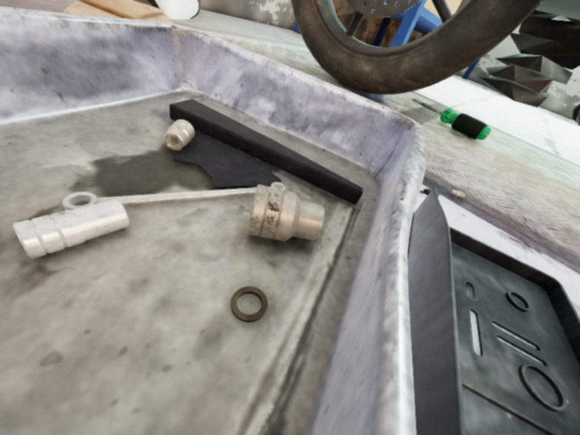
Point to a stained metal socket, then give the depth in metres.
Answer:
[271, 215], 0.139 metres

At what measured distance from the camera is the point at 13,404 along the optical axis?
7.9 cm

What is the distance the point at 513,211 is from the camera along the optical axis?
301 millimetres

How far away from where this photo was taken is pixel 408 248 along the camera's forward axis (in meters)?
0.17

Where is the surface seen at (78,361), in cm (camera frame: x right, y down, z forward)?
(-7.6, 5.2, 9.1)

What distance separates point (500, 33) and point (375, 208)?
1.370 ft

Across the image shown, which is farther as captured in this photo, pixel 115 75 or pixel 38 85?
pixel 115 75

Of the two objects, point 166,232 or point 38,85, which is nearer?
point 166,232

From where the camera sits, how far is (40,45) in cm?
17.7

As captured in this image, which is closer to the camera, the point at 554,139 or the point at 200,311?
the point at 200,311

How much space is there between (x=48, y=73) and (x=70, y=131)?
0.04 metres

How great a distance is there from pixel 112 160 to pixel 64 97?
7.8 cm

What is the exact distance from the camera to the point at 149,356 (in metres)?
0.10

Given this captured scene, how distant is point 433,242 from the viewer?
134 millimetres

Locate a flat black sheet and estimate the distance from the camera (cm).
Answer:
(221,168), 19.9 cm

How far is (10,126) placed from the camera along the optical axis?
17.3 cm

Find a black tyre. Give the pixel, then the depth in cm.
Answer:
(374, 75), 51.3 cm

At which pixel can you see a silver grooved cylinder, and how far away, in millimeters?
[87, 226], 118 millimeters

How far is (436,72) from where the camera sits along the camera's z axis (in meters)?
0.45

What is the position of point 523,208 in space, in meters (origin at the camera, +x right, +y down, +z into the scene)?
(0.303, -0.012, 0.318)

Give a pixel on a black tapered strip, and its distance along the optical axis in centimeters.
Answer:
[242,142], 22.3 centimeters

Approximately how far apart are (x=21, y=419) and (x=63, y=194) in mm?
110
